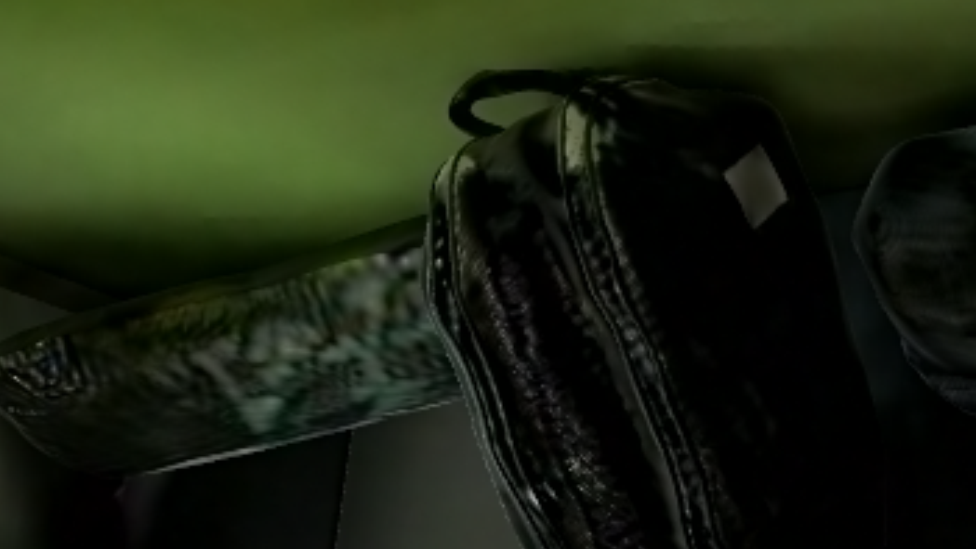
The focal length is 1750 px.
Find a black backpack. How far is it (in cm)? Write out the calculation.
Pixel: (617, 238)
Edge pixels: (474, 427), (844, 303)
Span in pixels = sqrt((844 - 474)^2 + (427 - 303)^2) = 390 px
Actual span: about 34.8 cm
Distance = focal length * actual span / span in pixels = 1750 * 34.8 / 390 = 156.2 cm
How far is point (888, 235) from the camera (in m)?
1.518
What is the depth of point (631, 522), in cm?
154.3
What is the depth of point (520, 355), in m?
1.539
